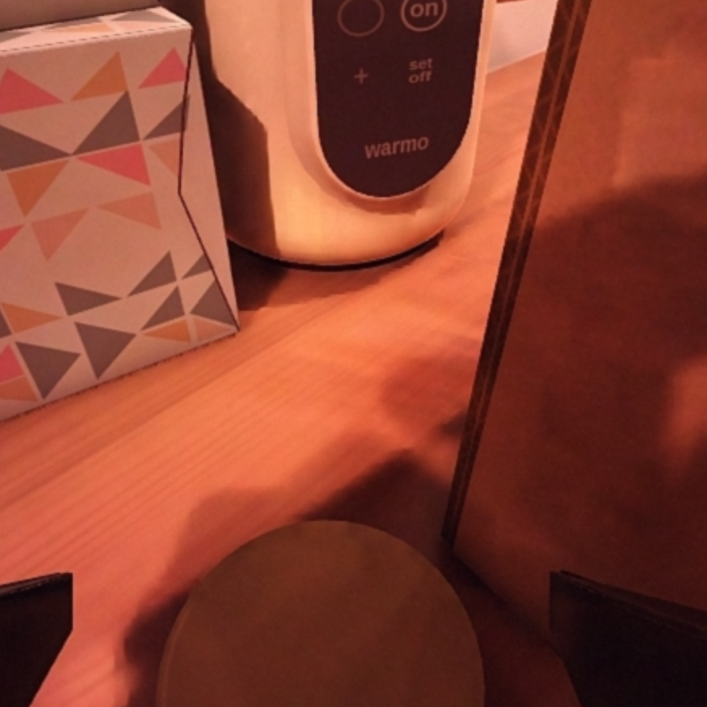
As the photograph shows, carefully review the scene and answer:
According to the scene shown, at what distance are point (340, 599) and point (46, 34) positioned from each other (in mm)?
172

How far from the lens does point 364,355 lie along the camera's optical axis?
0.25 m

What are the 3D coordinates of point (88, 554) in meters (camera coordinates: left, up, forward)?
(0.080, -0.061, 0.180)

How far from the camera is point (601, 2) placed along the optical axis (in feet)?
0.26

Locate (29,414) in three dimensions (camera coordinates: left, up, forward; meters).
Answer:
(0.121, -0.023, 0.221)

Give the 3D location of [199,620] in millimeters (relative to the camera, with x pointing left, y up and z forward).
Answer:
(34, -59, 133)

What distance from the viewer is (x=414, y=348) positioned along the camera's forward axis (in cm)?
24.9

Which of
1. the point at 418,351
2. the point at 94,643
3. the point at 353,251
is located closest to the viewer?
the point at 94,643

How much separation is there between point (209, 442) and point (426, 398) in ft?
0.27

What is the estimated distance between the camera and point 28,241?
0.606 ft

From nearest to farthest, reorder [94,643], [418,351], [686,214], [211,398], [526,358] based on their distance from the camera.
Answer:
[686,214]
[526,358]
[94,643]
[211,398]
[418,351]

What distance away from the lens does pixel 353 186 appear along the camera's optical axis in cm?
23.6

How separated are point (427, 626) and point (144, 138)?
0.16 meters

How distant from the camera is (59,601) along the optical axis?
0.10 metres

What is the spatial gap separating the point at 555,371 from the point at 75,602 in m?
0.15

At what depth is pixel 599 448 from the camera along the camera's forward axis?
0.380ft

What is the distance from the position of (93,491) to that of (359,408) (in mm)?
96

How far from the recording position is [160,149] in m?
0.19

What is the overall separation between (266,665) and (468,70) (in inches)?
8.21

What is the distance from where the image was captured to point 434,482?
0.20 metres

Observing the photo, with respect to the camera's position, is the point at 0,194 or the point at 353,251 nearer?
the point at 0,194

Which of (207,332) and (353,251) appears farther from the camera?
(353,251)

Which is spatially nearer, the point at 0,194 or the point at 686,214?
the point at 686,214
